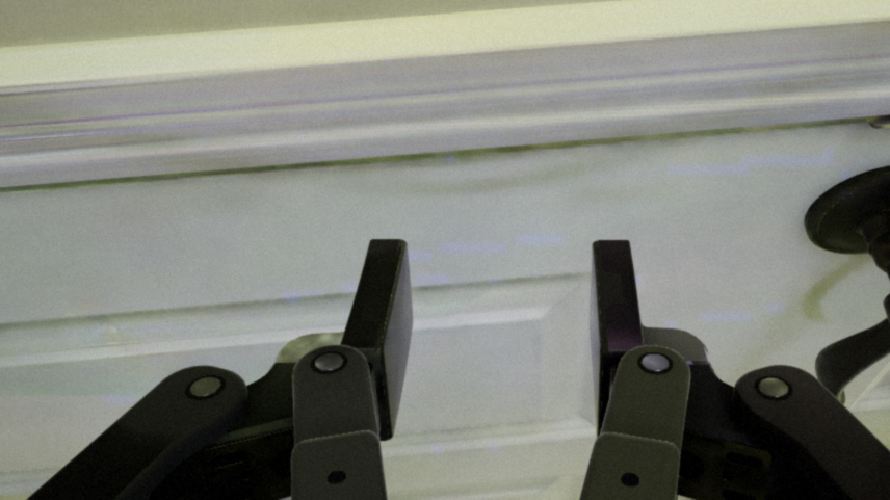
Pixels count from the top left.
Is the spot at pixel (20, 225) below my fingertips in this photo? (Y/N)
N.
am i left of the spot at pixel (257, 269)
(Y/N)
N.
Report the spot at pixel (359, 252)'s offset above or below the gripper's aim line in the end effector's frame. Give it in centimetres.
Down by 9 cm.
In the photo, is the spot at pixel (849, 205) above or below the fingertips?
Above.
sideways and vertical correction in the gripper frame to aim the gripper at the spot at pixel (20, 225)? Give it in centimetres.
Left by 19 cm and down by 6 cm.
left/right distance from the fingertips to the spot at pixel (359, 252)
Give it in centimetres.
Left by 7 cm.
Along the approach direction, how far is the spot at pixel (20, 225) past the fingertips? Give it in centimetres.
Approx. 14 cm.
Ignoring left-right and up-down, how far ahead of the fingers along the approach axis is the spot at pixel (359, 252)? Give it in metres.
Approx. 0.17 m.
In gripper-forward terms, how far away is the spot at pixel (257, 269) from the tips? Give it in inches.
Approx. 7 in.
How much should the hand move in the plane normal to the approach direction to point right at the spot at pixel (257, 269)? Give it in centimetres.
Left by 11 cm and down by 10 cm.
